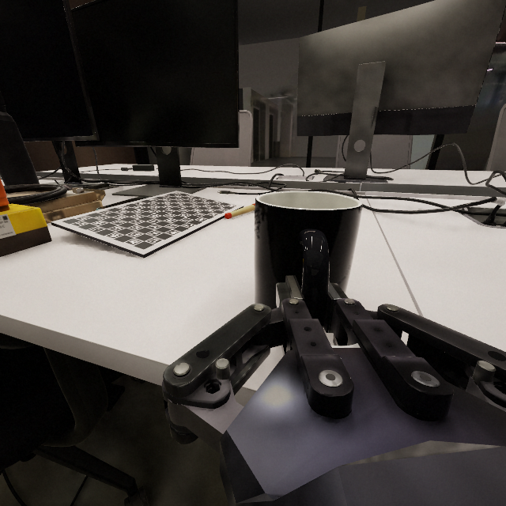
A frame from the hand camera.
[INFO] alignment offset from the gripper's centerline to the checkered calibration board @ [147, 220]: Left 23 centimetres, up 0 centimetres
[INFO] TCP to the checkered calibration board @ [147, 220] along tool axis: 27 centimetres
